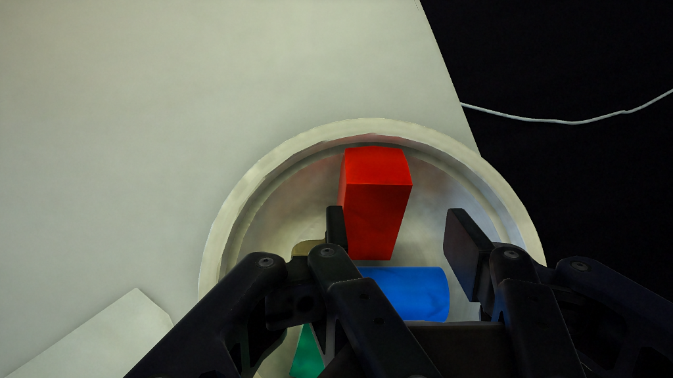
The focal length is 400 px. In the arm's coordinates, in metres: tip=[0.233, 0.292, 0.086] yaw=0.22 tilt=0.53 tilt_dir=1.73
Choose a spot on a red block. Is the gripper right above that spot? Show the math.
Red block: pixel (371, 182)
Where the gripper would land: (382, 227)
Gap right in the picture ~ -0.009 m
Gap up in the picture ~ 0.017 m
Picture right, in the arm's axes = (cos(yaw), sin(yaw)) = (cos(0.22), sin(0.22)) = (0.976, 0.218)
Picture up, in the arm's axes = (-sin(yaw), cos(yaw)) = (-0.218, 0.976)
Move = gap right * picture right + gap up * picture up = -0.009 * (0.976, 0.218) + 0.017 * (-0.218, 0.976) = (-0.012, 0.015) m
Target = tip + move = (0.233, 0.292) + (-0.012, 0.015) = (0.221, 0.307) m
Length of the move = sqrt((-0.012)**2 + 0.015**2) = 0.019 m
Lined up (within 0.02 m)? 0.019 < 0.02, so yes
